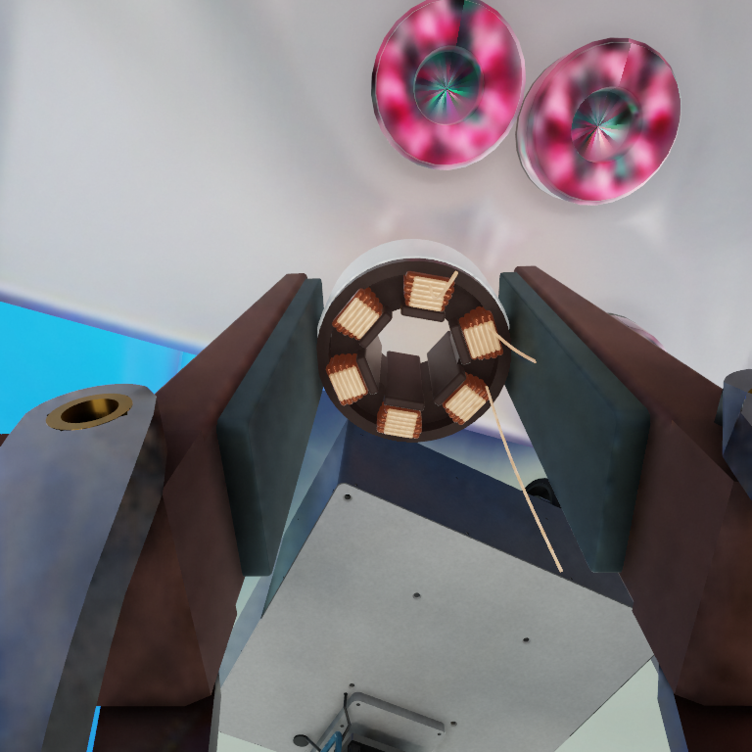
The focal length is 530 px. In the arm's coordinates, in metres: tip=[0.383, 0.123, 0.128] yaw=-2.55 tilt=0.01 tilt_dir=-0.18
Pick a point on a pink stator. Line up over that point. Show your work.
Pink stator: at (473, 91)
Where the gripper would land: (405, 269)
Offset right in the image: about 0.017 m
Offset up in the image: about 0.043 m
Image right, in the arm's axes = (cos(yaw), sin(yaw)) = (cos(-2.55), sin(-2.55)) = (-0.830, -0.558)
Image up, in the arm's axes = (-sin(yaw), cos(yaw)) = (0.558, -0.830)
Move = offset right * image right + offset up * image up = 0.017 * (-0.830, -0.558) + 0.043 * (0.558, -0.830) = (0.010, -0.045) m
Goal = tip + move = (0.383, 0.123) + (0.010, -0.045) = (0.393, 0.078) m
Distance to move = sqrt(0.010^2 + (-0.045)^2) = 0.046 m
Lined up before the move (within 0.02 m)? 0.046 >= 0.02, so no
